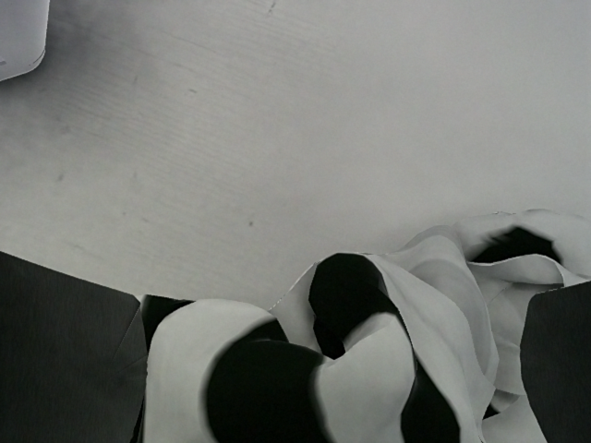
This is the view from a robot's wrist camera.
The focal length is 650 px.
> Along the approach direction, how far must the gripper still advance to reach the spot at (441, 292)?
80 mm.
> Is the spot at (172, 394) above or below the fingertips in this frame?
Below.
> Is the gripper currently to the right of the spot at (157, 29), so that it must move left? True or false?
True.
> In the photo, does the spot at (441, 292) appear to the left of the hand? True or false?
False.
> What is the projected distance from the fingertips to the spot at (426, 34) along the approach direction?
249 mm.
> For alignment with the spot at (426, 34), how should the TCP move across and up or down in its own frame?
Right 58 mm / down 34 mm.
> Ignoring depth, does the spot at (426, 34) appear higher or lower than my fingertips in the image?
Higher.
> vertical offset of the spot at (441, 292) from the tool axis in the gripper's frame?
Down 61 mm.
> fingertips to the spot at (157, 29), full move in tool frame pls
Left 70 mm / down 30 mm / forward 242 mm.
